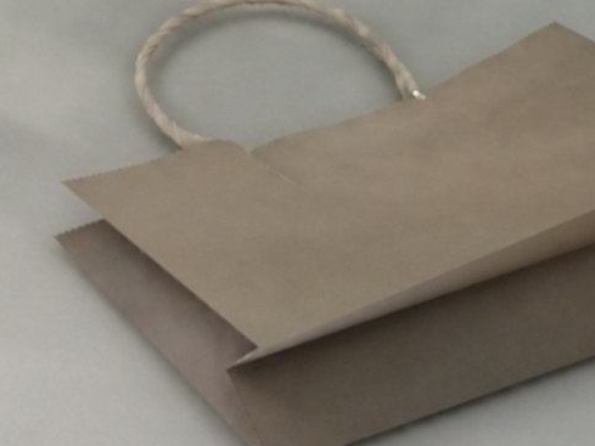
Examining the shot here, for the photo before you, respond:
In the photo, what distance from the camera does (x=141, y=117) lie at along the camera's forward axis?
5.493 ft

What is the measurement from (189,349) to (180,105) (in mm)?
147

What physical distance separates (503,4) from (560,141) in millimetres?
152

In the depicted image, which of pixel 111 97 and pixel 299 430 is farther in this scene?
pixel 111 97

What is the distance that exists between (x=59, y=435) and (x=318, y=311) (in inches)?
4.07

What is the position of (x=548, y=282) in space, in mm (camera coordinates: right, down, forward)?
(88, 21, 1568)

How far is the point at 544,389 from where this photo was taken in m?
1.56

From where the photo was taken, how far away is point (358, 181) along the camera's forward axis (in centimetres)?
159.1

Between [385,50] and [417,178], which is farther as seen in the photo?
[385,50]

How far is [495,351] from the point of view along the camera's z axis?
1558 mm

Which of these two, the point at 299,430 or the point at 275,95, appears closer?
the point at 299,430

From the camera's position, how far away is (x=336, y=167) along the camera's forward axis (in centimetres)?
160.8

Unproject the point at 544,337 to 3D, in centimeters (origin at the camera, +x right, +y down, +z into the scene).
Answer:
(8.7, 4.0, 156.5)

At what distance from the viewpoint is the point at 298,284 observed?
5.007 ft

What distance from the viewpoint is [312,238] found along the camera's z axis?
1.55m

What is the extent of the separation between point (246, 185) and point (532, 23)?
0.18 meters

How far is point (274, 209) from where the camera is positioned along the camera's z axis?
157.8cm

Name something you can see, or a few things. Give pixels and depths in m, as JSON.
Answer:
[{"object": "brown paper bag", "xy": [584, 157], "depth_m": 1.578}]
